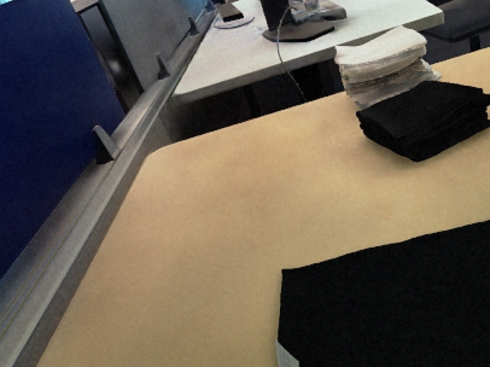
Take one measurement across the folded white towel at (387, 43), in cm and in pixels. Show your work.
Actual span ~ 17.1 cm
Opposite edges: (334, 61), (418, 33)
Apparent span = sqrt((418 - 334)**2 + (61 - 33)**2) = 89 px
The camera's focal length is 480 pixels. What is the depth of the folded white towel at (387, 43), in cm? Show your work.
Depth = focal length * actual span / apparent span = 480 * 17.1 / 89 = 92.2 cm
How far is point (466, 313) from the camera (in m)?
0.479
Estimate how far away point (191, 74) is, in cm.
150.3
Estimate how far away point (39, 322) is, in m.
0.652
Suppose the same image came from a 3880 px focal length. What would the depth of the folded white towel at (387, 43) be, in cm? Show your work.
Depth = focal length * actual span / apparent span = 3880 * 17.1 / 89 = 745.5 cm
